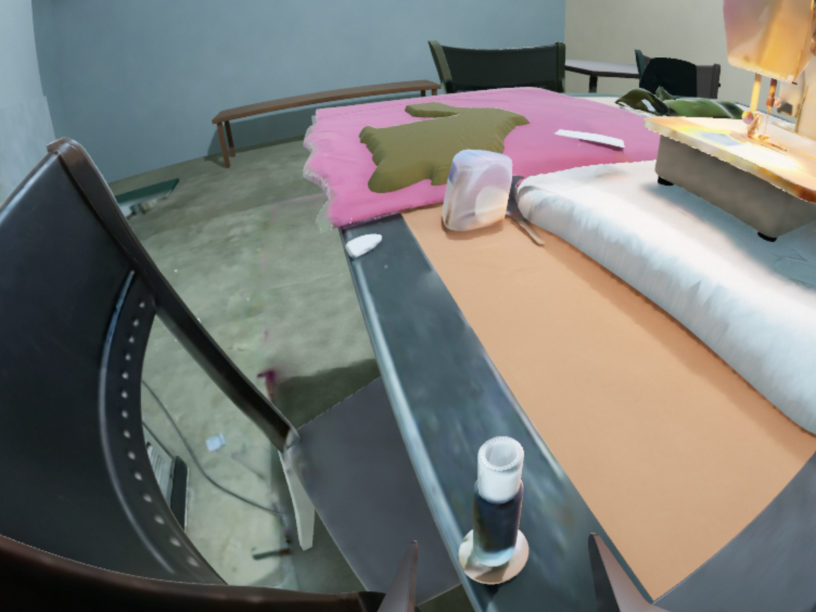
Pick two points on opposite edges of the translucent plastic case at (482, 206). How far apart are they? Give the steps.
Physical size ≈ 5.3 cm
Opposite edges: (443, 203), (506, 209)
Size in the image = √((506 − 443)² + (209 − 203)²) = 63 px
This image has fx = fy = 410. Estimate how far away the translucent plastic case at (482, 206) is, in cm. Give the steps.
Depth = focal length × physical size / size in the image = 410 × 5.3 / 63 = 34.5 cm
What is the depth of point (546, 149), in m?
0.515
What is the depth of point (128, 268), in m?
0.302
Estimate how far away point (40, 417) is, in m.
0.133
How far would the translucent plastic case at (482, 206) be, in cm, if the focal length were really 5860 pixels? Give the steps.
Depth = focal length × physical size / size in the image = 5860 × 5.3 / 63 = 493.0 cm
